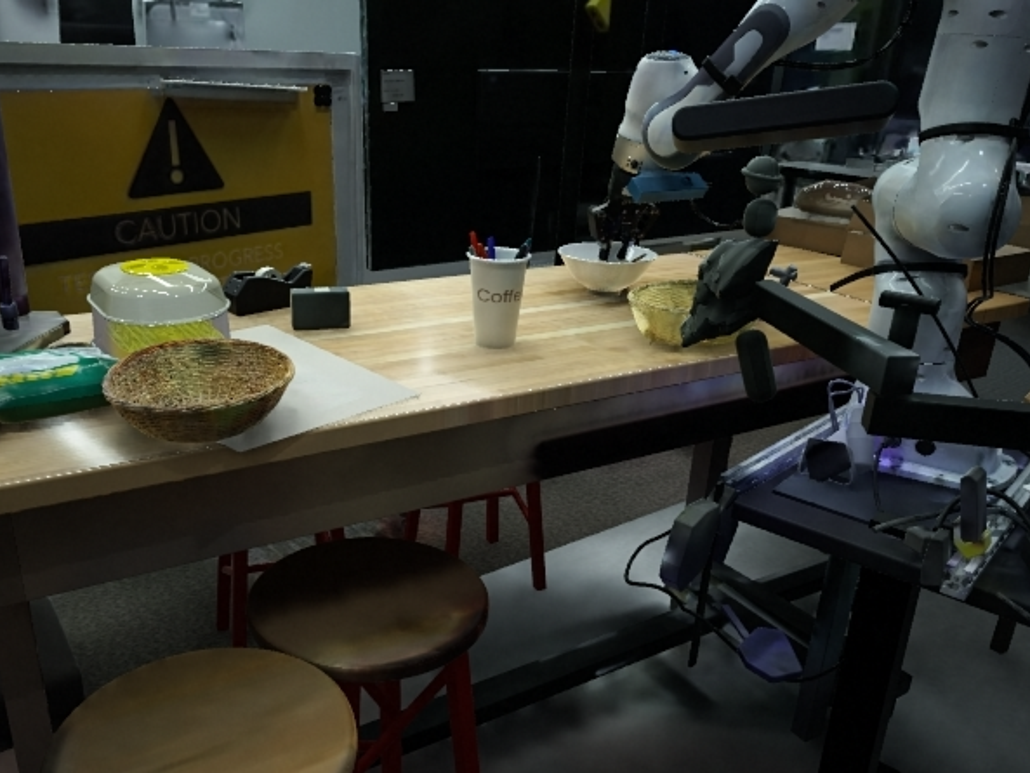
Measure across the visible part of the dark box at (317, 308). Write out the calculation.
True span ≈ 9.1 cm
Edge pixels: (290, 310), (350, 307)
Span in pixels = sqrt((350 - 290)^2 + (310 - 307)^2) = 60 px
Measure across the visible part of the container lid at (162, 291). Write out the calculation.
True span ≈ 18.5 cm
Edge pixels: (90, 291), (224, 291)
Span in pixels = 224 - 90 = 134 px
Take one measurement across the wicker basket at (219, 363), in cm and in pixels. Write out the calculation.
True span ≈ 19.4 cm
Edge pixels: (102, 389), (286, 389)
Span in pixels = 286 - 102 = 184 px
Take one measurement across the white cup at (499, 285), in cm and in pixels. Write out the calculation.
True span ≈ 15.0 cm
Edge pixels: (499, 248), (499, 349)
Span in pixels = 349 - 248 = 101 px
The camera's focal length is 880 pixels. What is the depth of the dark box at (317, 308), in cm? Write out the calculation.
Distance from the camera = focal length * true span / span in pixels = 880 * 9.1 / 60 = 133.5 cm
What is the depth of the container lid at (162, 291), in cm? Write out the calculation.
Distance from the camera = focal length * true span / span in pixels = 880 * 18.5 / 134 = 121.5 cm
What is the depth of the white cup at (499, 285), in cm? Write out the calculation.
Distance from the camera = focal length * true span / span in pixels = 880 * 15.0 / 101 = 130.7 cm
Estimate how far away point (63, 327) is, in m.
1.284
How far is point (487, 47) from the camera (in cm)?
252.9
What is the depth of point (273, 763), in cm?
92.9
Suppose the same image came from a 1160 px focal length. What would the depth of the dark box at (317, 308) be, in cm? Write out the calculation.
Distance from the camera = focal length * true span / span in pixels = 1160 * 9.1 / 60 = 175.9 cm
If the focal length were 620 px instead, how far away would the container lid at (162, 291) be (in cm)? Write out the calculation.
Distance from the camera = focal length * true span / span in pixels = 620 * 18.5 / 134 = 85.6 cm
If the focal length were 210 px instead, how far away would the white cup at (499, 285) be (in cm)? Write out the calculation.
Distance from the camera = focal length * true span / span in pixels = 210 * 15.0 / 101 = 31.2 cm
